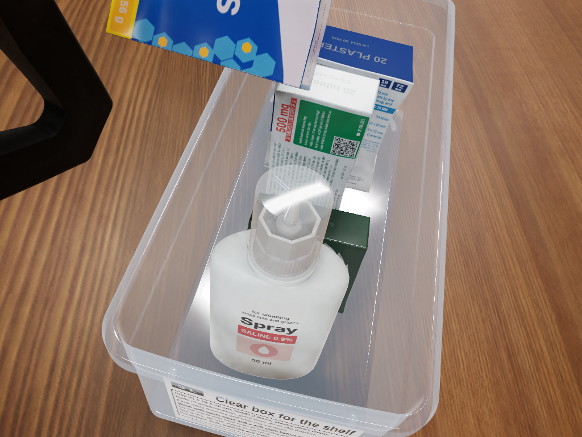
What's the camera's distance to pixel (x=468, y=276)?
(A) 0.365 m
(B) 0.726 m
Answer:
A
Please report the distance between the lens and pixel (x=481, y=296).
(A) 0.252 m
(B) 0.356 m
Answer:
B
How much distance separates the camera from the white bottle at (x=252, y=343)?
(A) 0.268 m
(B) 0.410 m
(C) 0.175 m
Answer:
A
